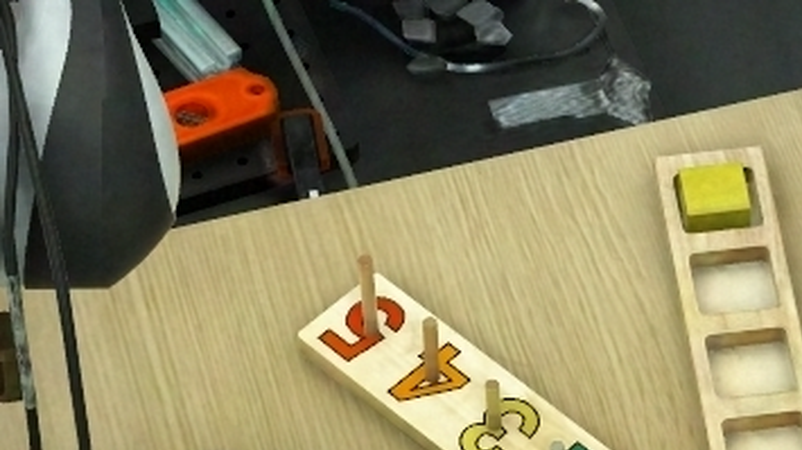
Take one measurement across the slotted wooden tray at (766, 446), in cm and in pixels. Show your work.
Actual span ≈ 5.5 cm
Edges: (687, 345), (799, 323)
Apparent span = √((799 − 687)² + (345 − 323)²) = 114 px
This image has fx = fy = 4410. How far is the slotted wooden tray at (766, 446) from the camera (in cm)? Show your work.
Depth = focal length × actual span / apparent span = 4410 × 5.5 / 114 = 212.8 cm
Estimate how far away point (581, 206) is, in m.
2.157
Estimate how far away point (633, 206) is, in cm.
215.6
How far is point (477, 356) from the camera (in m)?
2.084
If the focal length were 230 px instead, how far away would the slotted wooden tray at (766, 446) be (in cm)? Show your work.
Depth = focal length × actual span / apparent span = 230 × 5.5 / 114 = 11.1 cm
